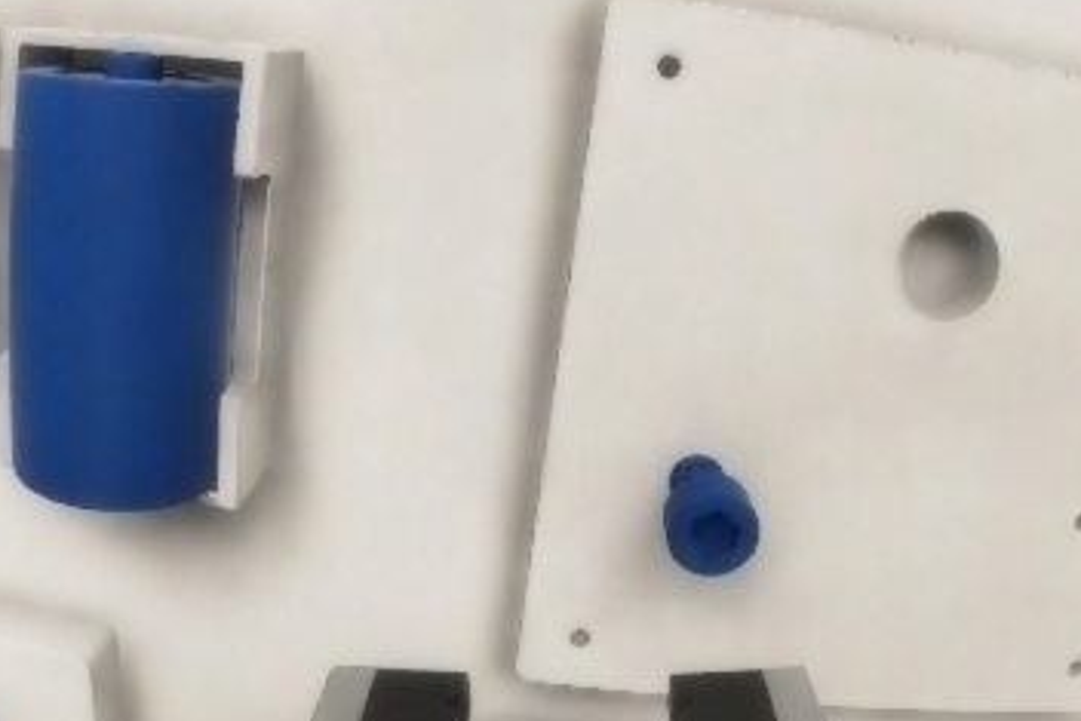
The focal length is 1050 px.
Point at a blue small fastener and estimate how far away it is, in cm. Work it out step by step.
Location: (701, 498)
Edges: (664, 515), (757, 515)
Apparent size = 757 - 664 = 93 px
Actual size ≈ 1.2 cm
Depth = focal length * actual size / apparent size = 1050 * 1.2 / 93 = 13.5 cm
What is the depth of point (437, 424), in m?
0.16
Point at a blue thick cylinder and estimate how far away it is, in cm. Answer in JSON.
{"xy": [124, 406], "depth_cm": 12.9}
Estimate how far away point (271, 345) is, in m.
0.15
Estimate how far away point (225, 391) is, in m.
0.14
